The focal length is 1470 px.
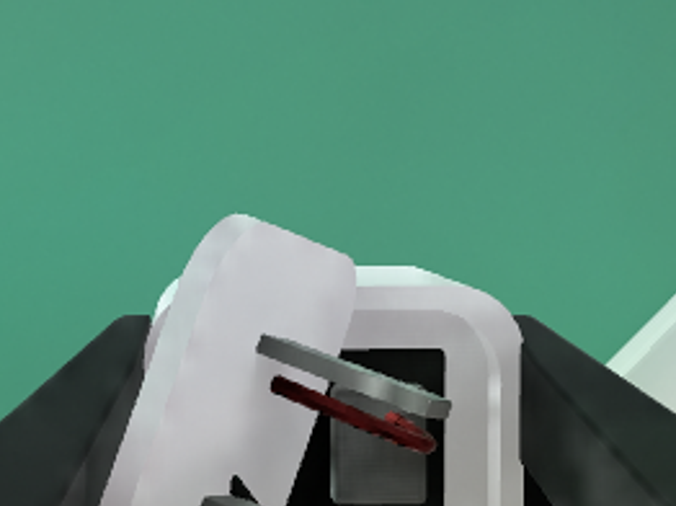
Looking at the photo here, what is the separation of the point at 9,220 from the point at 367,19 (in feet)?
0.171

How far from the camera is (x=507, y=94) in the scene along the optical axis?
0.617 feet

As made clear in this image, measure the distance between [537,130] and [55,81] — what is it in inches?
2.42

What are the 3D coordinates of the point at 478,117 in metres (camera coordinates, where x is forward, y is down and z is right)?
(0.188, -0.017, 0.018)

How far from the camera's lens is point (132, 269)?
7.34 inches

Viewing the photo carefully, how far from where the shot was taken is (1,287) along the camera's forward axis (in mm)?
186

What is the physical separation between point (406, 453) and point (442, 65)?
75 mm

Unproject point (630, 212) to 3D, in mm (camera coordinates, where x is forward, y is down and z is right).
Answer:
(190, -5, 37)

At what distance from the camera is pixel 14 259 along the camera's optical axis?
0.185 metres

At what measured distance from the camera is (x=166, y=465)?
95mm

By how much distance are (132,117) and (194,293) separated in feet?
0.317

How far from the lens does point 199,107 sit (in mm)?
186

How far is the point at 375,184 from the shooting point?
0.615ft

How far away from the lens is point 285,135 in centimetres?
18.7
